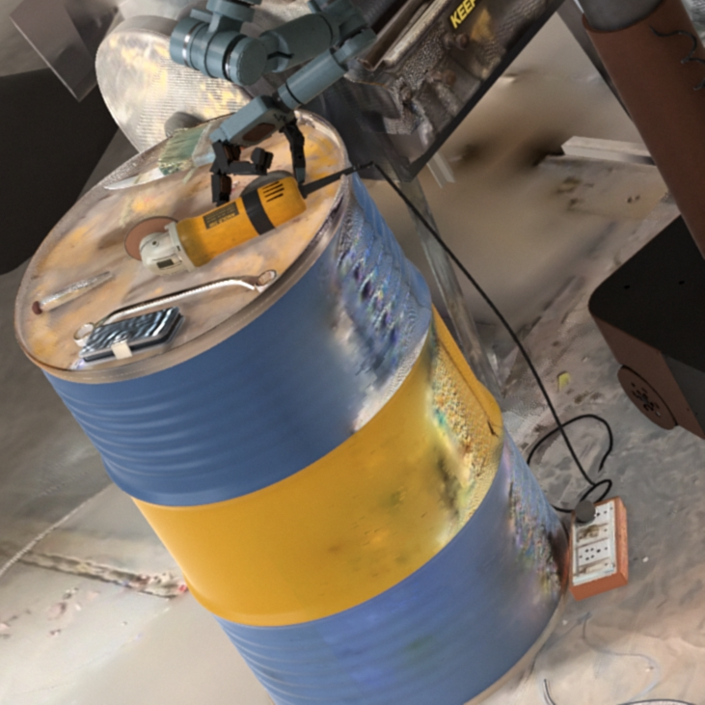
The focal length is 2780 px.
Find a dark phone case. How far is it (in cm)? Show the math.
Location: (138, 331)
Opposite edges: (80, 350), (182, 323)
Apparent size = sqrt((182 - 80)**2 + (350 - 323)**2) = 106 px
Actual size ~ 16.8 cm
Distance = focal length * actual size / apparent size = 2780 * 16.8 / 106 = 440.6 cm
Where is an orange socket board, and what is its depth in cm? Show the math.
Location: (592, 563)
Opposite edges: (569, 548), (627, 548)
Apparent size = 627 - 569 = 58 px
Actual size ~ 10.2 cm
Distance = focal length * actual size / apparent size = 2780 * 10.2 / 58 = 488.9 cm
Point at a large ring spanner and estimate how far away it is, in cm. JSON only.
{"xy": [219, 283], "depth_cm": 428.7}
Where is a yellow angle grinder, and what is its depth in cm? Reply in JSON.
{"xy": [156, 247], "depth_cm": 438.9}
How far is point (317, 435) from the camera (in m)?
4.37
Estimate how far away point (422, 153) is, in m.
4.86
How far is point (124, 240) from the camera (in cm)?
442.9
